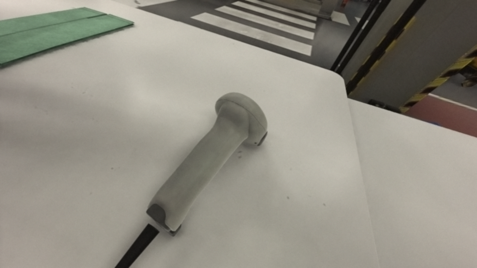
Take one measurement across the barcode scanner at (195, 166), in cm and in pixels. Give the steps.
Physical size ≈ 12.5 cm
Edges: (149, 216), (256, 103)
Apparent size = √((256 − 149)² + (216 − 103)²) = 156 px
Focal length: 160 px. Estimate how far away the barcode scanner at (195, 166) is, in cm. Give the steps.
Depth = focal length × physical size ÷ apparent size = 160 × 12.5 ÷ 156 = 12.8 cm
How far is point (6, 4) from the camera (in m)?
0.388
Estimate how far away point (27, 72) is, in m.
0.249
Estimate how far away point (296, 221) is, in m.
0.168
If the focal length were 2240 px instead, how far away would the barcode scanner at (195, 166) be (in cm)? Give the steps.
Depth = focal length × physical size ÷ apparent size = 2240 × 12.5 ÷ 156 = 179.5 cm
